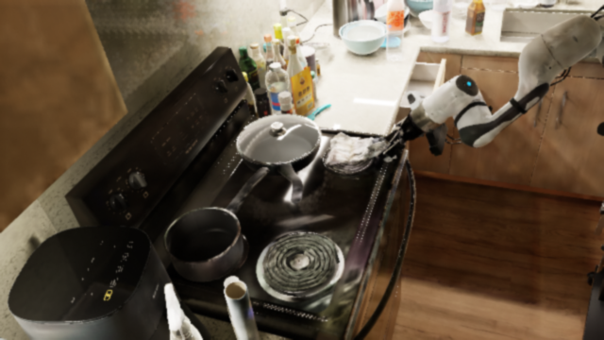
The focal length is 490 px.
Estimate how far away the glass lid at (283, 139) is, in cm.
159.4
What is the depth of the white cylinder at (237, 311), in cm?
91.6
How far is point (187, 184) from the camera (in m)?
1.455
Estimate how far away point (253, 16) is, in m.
1.953
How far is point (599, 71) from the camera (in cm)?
206.2
